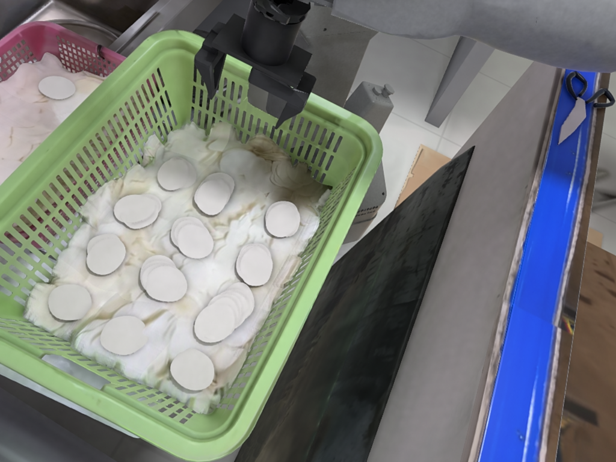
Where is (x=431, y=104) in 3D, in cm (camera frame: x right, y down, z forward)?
(65.1, -66.3, 227.9)

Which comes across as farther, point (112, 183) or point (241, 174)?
point (241, 174)

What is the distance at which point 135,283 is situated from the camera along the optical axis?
2.207ft

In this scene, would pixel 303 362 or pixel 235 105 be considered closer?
pixel 235 105

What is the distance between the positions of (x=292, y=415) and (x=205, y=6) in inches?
44.85

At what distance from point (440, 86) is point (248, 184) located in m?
1.85

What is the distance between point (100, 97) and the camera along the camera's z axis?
2.113ft

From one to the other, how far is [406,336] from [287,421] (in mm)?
496

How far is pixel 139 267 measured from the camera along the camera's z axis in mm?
689

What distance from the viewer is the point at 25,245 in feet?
1.99

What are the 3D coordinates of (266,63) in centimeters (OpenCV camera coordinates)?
(-4.6, -18.5, 47.7)

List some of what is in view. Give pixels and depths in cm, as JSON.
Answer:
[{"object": "green plastic basket", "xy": [105, 101], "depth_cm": 65.2}, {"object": "pink plastic basket", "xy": [43, 37], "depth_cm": 82.1}]

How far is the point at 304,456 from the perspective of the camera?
80.4cm

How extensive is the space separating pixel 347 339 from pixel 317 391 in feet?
0.43

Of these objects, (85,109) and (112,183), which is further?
(112,183)

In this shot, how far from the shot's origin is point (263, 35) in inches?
17.69

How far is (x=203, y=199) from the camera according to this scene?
2.424 ft

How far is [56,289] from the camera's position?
65.8cm
